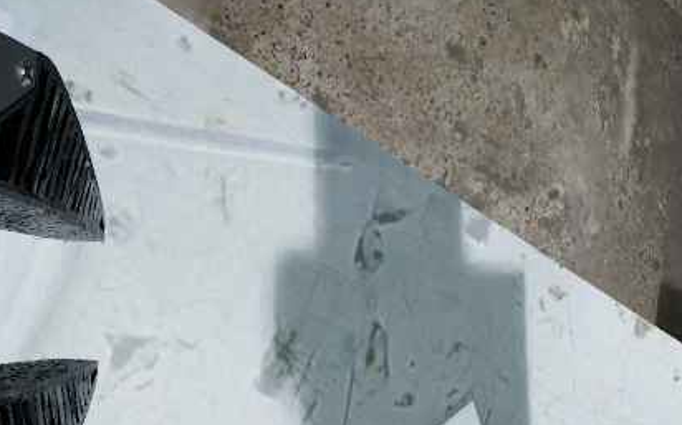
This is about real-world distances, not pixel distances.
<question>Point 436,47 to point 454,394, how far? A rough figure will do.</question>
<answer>46 in</answer>
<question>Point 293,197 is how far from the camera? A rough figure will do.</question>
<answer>14 in</answer>
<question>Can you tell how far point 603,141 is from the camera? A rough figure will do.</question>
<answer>71 in</answer>
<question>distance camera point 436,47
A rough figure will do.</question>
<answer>59 in</answer>
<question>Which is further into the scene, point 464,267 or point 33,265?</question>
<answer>point 464,267</answer>
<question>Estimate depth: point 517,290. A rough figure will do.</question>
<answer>18 in</answer>
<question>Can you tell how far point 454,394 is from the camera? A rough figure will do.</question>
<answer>16 in</answer>
